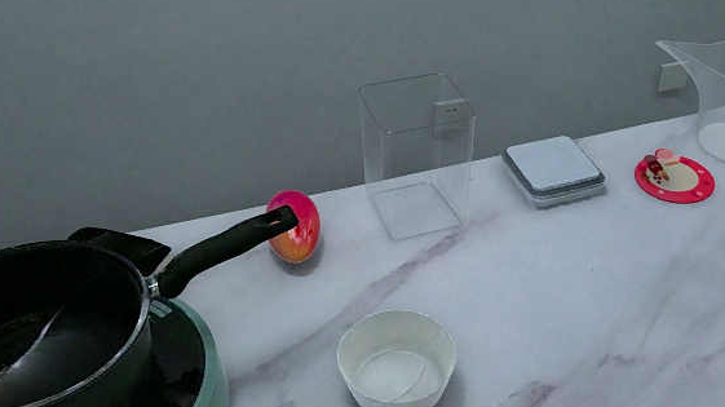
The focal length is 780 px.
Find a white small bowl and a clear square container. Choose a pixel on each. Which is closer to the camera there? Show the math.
White small bowl: at (399, 371), depth ≈ 80.8 cm
Clear square container: at (401, 177), depth ≈ 91.2 cm
Depths: 80.8 < 91.2
Answer: white small bowl
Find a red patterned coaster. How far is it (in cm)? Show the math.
Pixel: (679, 181)
Edges: (638, 163), (710, 195)
Apparent size = √((710 − 638)² + (195 − 163)²) = 79 px
Actual size ≈ 11.2 cm
Depth = focal length × actual size / apparent size = 780 × 11.2 / 79 = 110.6 cm
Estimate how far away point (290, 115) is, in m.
1.797
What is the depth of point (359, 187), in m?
1.066
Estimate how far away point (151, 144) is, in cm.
170.7
